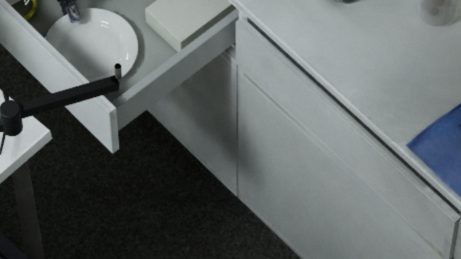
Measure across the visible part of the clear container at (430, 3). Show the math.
True size ≈ 7.4 cm
Edges: (418, 2), (457, 7)
Apparent size = √((457 - 418)² + (7 - 2)²) = 39 px
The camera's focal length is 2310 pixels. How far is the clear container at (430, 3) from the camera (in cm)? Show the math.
Depth = focal length · true size / apparent size = 2310 · 7.4 / 39 = 438.3 cm
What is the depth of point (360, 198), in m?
4.527
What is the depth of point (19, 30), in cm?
449.0
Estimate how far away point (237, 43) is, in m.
4.529
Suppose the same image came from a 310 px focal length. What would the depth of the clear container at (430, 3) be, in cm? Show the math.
Depth = focal length · true size / apparent size = 310 · 7.4 / 39 = 58.8 cm
